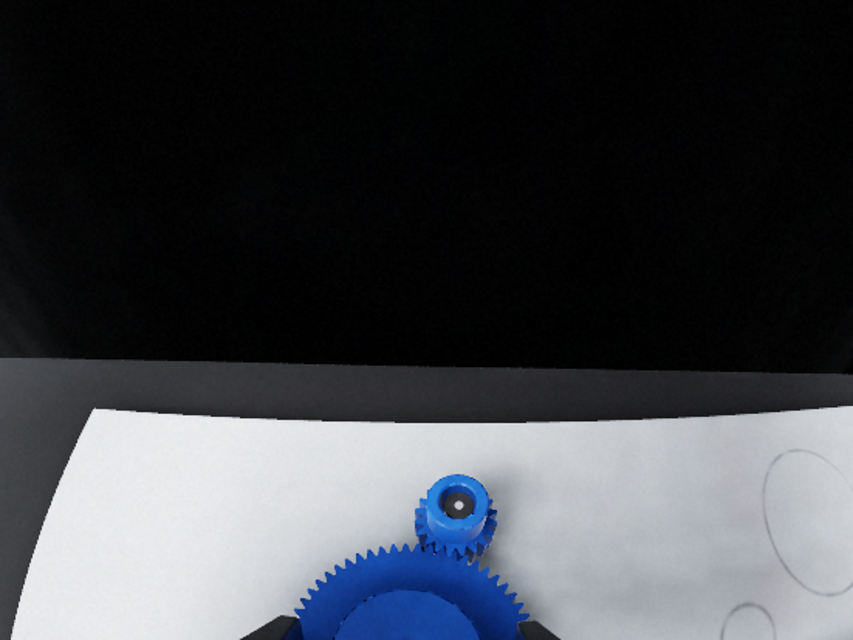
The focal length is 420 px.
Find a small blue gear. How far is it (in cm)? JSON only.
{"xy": [435, 530], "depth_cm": 10.0}
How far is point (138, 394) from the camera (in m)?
0.155
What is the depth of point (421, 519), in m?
0.106
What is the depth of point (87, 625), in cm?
8.3
